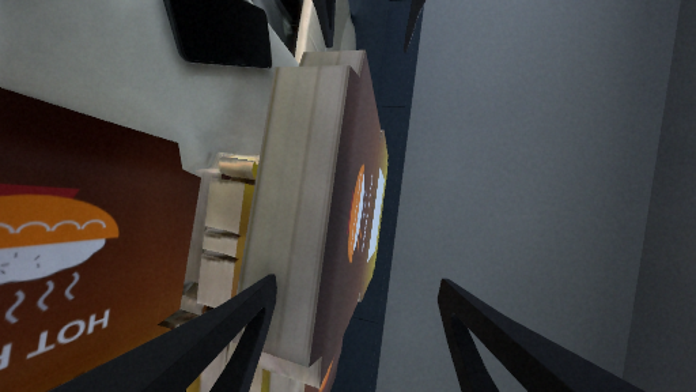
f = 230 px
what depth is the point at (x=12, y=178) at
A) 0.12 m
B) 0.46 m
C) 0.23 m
A
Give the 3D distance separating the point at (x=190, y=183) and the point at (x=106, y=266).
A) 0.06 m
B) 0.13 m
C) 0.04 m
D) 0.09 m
D
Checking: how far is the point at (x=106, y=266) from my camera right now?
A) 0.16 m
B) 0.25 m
A
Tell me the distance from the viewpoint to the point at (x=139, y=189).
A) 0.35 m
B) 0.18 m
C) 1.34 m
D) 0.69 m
B
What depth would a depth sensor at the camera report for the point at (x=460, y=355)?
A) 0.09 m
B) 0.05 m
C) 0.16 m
A
